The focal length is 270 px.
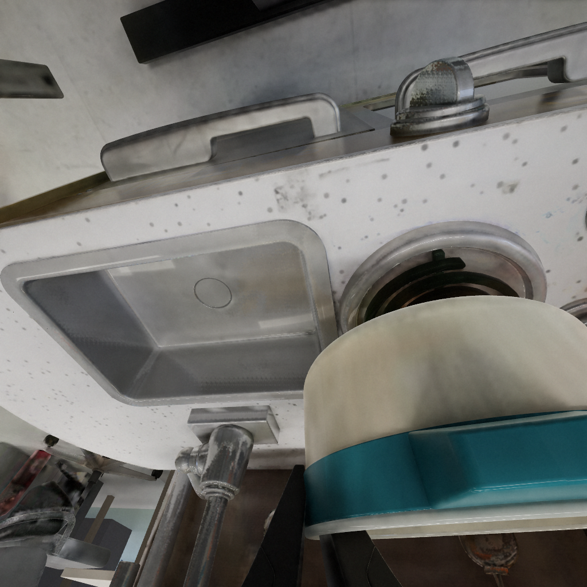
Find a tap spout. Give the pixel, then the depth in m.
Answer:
(196,574), 0.205 m

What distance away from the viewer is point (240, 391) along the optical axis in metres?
0.277

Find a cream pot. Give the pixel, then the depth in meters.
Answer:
(468, 395), 0.068 meters

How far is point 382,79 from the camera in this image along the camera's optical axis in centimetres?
56.0

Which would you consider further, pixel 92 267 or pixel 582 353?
pixel 92 267

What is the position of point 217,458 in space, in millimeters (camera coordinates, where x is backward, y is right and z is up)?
(-259, -73, -158)

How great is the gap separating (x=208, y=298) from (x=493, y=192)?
25.6 centimetres

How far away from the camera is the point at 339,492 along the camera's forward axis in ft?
0.240

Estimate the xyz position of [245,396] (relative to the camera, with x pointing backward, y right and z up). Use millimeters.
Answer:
(-277, -50, -105)

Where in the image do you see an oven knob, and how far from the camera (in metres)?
[435,93], 0.162 metres

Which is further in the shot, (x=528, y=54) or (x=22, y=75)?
(x=528, y=54)

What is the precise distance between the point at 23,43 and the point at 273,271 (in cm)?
80.4

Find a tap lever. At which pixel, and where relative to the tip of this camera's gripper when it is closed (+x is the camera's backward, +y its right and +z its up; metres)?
(182, 466), offset (-0.167, -0.121, -0.105)

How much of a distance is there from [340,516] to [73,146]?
3.081ft

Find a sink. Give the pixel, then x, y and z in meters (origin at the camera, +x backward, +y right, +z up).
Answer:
(161, 331), at (-0.328, -0.159, -0.046)

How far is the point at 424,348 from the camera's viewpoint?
8.0cm

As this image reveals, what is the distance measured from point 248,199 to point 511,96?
10.68 inches

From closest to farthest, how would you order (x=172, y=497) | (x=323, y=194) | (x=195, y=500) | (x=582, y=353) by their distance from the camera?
1. (x=582, y=353)
2. (x=323, y=194)
3. (x=172, y=497)
4. (x=195, y=500)

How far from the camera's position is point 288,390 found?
26.8cm

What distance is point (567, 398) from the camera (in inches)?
2.48

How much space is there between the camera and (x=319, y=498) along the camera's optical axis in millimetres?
80

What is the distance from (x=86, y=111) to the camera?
63.5cm
